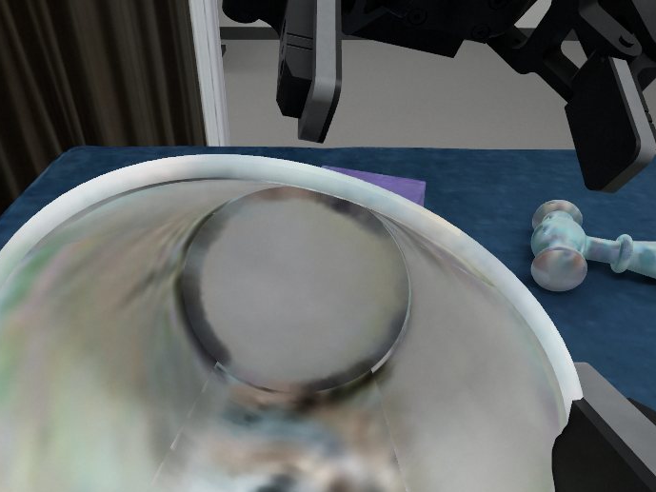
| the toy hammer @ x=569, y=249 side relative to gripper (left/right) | right |
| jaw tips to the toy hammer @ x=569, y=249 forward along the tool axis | 28 cm |
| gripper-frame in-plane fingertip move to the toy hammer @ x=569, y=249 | right: 16 cm and down: 4 cm |
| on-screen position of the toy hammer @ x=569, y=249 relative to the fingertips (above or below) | above |
